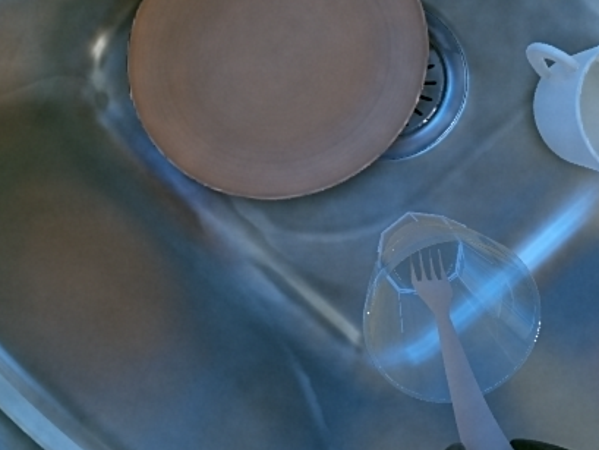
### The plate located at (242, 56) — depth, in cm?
28.6cm

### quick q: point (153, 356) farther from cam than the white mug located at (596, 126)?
No

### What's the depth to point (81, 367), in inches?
6.3in

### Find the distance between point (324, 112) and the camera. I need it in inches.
11.5in

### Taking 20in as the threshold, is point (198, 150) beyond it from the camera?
No

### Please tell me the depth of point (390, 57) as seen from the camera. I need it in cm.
27.7cm

